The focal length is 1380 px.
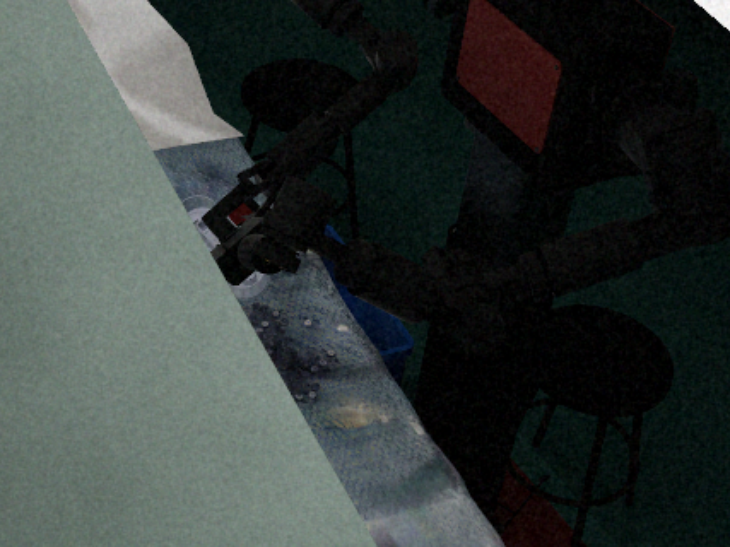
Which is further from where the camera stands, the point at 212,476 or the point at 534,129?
the point at 534,129

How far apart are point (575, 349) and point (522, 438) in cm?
49.5

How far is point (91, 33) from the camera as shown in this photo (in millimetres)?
2846

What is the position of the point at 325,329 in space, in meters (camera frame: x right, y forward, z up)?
(-0.064, 2.235, -0.090)

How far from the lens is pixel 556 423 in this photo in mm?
3187

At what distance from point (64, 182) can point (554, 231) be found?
3.212 feet

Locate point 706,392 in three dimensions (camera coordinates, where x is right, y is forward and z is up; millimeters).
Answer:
(829, 3328, -288)

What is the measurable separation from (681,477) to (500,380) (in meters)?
0.793

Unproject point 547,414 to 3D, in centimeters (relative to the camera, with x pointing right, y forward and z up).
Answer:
(40.1, 301.8, -31.0)

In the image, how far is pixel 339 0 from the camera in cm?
201.9

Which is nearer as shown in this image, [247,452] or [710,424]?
[247,452]

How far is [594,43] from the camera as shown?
77.45 inches

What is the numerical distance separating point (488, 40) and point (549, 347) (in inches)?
30.10

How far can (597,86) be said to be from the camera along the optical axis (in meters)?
1.956

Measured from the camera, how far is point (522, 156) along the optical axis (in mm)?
2159

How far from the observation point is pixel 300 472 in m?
1.326

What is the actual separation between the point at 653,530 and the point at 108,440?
1898 millimetres

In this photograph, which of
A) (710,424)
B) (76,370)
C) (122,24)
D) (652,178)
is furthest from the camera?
(710,424)

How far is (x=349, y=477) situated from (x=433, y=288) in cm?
41.2

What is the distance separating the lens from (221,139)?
260.2 centimetres

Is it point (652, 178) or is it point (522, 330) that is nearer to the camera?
point (652, 178)

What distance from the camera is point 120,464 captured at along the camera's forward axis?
1308 millimetres

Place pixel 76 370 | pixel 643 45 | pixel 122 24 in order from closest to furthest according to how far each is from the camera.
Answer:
pixel 76 370, pixel 643 45, pixel 122 24
